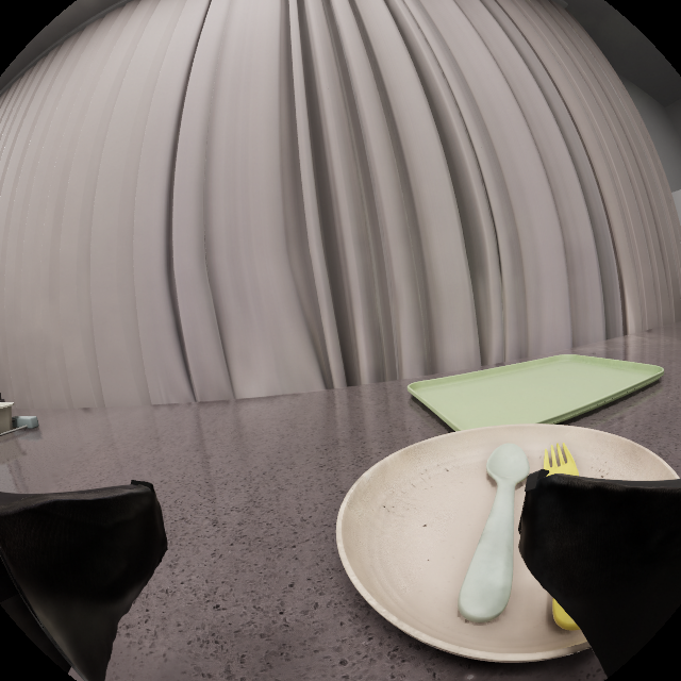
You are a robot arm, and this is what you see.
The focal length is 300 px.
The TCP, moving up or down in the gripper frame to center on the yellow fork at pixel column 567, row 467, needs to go 0.026 m down.
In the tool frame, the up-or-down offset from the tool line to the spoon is 0.043 m down.
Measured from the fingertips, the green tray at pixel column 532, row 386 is 0.430 m away.
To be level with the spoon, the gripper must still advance 0.030 m.
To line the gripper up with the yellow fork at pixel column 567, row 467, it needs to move 0.157 m to the right.
